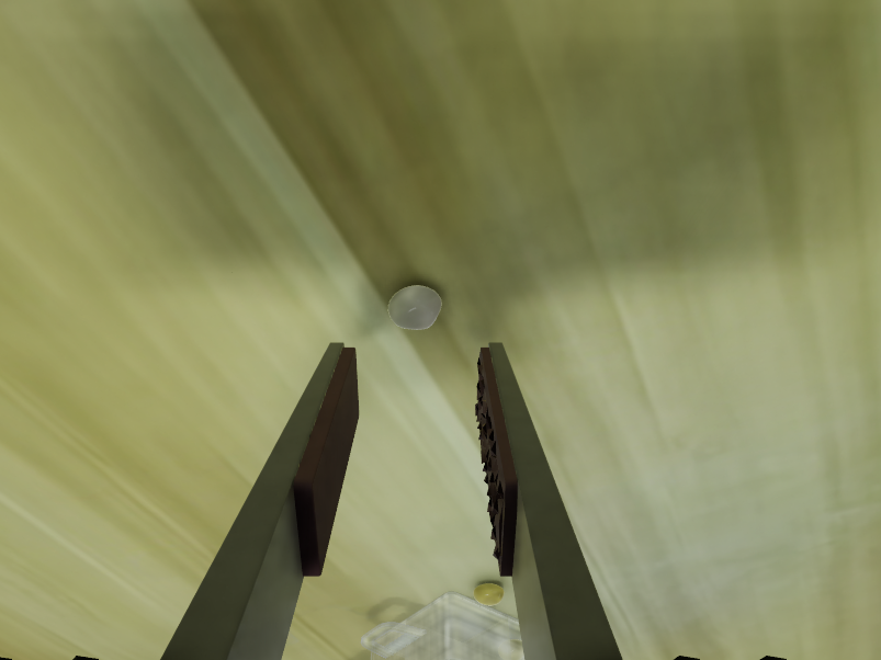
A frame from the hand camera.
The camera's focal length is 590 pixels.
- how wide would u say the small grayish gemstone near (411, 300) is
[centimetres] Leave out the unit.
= 1.4
